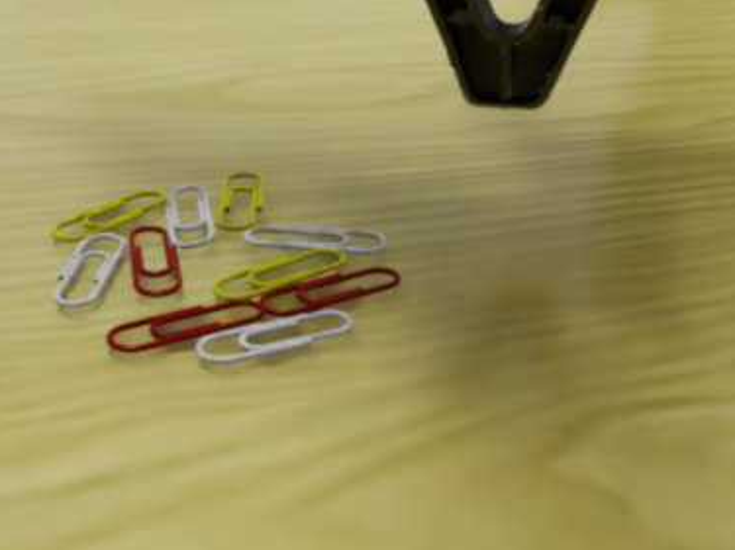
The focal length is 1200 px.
[request] Compute the depth of the white paper clip located at (242, 331) in camera coordinates. Roughly is fine.
[reply] 20cm
[request] Compute the depth of the red paper clip located at (112, 333) in camera coordinates. Roughly is fine.
[reply] 20cm
[request] Compute the depth of the surface at (387, 523) in camera coordinates. Roughly is fine.
[reply] 16cm
[request] Compute the depth of the surface at (510, 114) in camera coordinates. Roughly is fine.
[reply] 31cm
